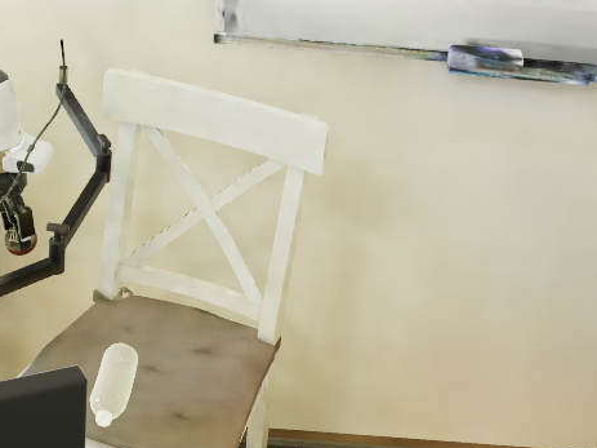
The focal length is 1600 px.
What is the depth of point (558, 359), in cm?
338.4
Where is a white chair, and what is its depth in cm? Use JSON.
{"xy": [298, 134], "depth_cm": 280.1}
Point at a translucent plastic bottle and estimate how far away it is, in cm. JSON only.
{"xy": [106, 393], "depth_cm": 273.5}
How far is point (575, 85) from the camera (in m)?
2.998
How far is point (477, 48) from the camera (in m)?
2.936
